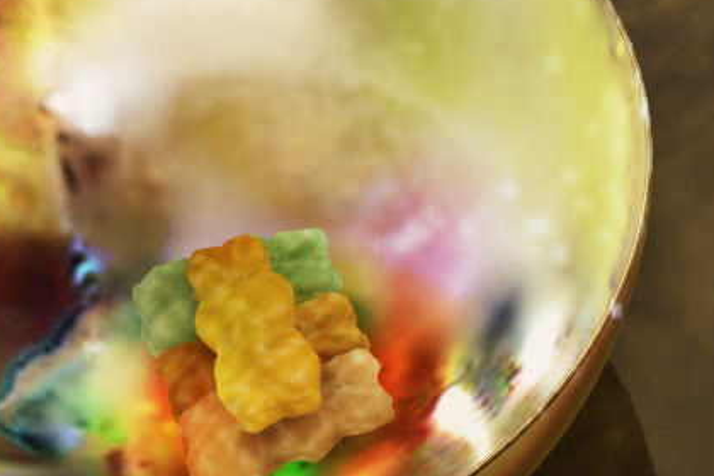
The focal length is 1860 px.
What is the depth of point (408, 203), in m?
0.295
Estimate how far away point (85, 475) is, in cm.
27.4
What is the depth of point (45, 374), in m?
0.282
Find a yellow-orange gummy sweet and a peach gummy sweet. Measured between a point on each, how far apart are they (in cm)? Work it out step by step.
Yellow-orange gummy sweet: pixel (252, 323), depth ≈ 27.2 cm
Peach gummy sweet: pixel (209, 458), depth ≈ 26.9 cm
Gap across the image ≈ 2.0 cm
Depth gap = 27.2 - 26.9 = 0.3 cm
Straight-line distance = sqrt(gap across the image^2 + depth gap^2) = sqrt(2.0^2 + 0.3^2) = 2.0 cm
